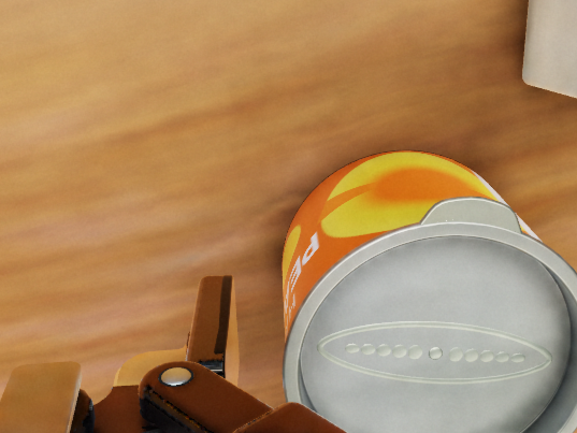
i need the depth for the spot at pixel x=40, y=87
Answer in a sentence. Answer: By my estimate, the spot at pixel x=40, y=87 is 19.1 cm from the camera.
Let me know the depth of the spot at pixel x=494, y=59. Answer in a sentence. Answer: The camera is separated from the spot at pixel x=494, y=59 by 19.1 cm.
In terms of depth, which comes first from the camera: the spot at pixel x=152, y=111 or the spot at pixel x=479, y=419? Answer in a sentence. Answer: Between the spot at pixel x=152, y=111 and the spot at pixel x=479, y=419, the one closer to the camera is the spot at pixel x=479, y=419.
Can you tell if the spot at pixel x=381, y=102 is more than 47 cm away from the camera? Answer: no
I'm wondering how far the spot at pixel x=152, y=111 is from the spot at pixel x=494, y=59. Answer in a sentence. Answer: The 3D distance between the spot at pixel x=494, y=59 and the spot at pixel x=152, y=111 comes to 8.7 cm.
